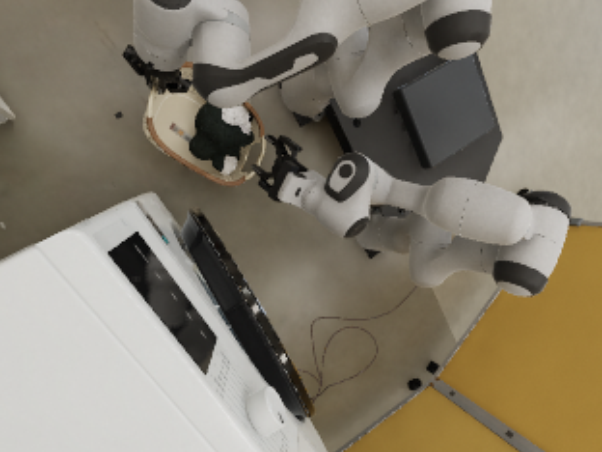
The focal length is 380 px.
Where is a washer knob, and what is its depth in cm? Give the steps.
Location: (265, 398)
Edges: (255, 392), (275, 432)
Apparent span = √((275 - 255)² + (432 - 392)²) = 45 px
Physical span ≈ 5.2 cm
Distance from the camera = focal length × physical span / apparent span = 380 × 5.2 / 45 = 43.9 cm
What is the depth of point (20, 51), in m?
0.892
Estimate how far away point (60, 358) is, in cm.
33.6
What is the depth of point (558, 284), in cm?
140.3
